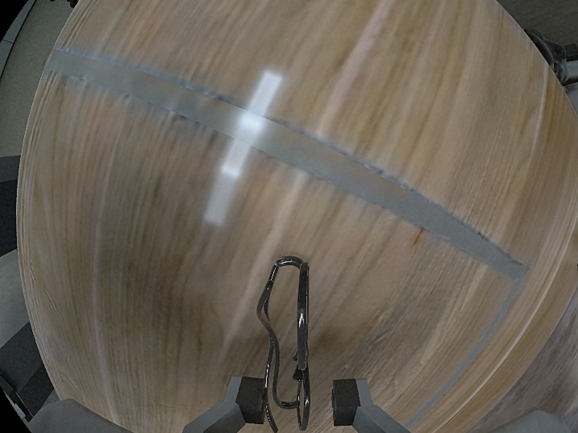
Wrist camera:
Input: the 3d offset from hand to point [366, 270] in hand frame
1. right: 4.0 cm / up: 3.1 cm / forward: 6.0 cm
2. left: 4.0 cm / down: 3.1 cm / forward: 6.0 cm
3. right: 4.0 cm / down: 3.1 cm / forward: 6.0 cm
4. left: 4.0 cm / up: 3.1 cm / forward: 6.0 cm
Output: 1
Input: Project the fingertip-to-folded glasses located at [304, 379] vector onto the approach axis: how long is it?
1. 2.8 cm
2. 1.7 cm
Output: 1
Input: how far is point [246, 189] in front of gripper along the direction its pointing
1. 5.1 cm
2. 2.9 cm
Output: 1
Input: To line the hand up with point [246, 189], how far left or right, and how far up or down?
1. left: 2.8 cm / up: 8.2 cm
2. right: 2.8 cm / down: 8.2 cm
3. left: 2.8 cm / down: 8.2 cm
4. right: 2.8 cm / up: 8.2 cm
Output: 1
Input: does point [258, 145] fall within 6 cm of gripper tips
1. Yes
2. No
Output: 2
